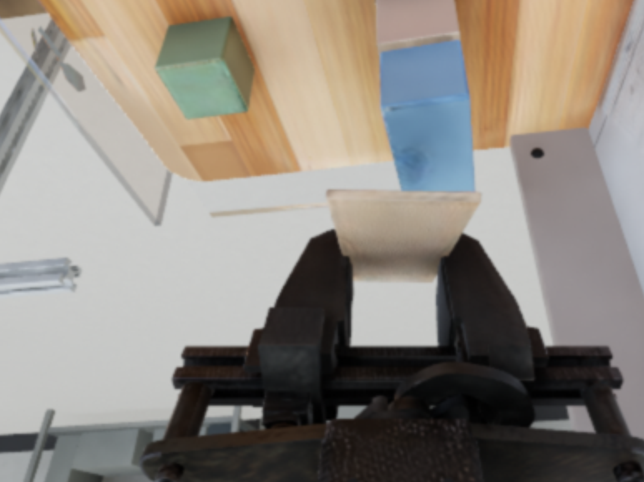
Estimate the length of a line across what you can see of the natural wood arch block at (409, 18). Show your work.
Physical size ≈ 2.9 cm
Edge pixels: (376, 24), (455, 12)
Size in the image = √((455 − 376)² + (24 − 12)²) = 80 px
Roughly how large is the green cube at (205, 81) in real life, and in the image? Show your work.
Physical size ≈ 4.0 cm
Edge pixels: (197, 21), (211, 116)
Size in the image = √((211 − 197)² + (116 − 21)²) = 96 px
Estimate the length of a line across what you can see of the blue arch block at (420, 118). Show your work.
Physical size ≈ 2.9 cm
Edge pixels: (384, 121), (470, 115)
Size in the image = √((470 − 384)² + (121 − 115)²) = 86 px
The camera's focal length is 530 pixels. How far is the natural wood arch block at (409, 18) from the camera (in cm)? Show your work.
Depth = focal length × physical size / size in the image = 530 × 2.9 / 80 = 19.2 cm
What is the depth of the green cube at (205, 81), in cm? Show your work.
Depth = focal length × physical size / size in the image = 530 × 4.0 / 96 = 22.1 cm
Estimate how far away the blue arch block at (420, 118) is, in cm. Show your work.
Depth = focal length × physical size / size in the image = 530 × 2.9 / 86 = 17.9 cm
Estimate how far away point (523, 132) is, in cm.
29.2
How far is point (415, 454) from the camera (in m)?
0.094
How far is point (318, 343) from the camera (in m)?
0.112
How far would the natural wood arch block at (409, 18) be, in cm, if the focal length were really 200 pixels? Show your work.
Depth = focal length × physical size / size in the image = 200 × 2.9 / 80 = 7.2 cm
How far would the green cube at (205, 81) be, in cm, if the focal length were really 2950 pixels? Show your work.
Depth = focal length × physical size / size in the image = 2950 × 4.0 / 96 = 122.9 cm
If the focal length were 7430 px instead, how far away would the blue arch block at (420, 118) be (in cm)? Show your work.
Depth = focal length × physical size / size in the image = 7430 × 2.9 / 86 = 250.5 cm
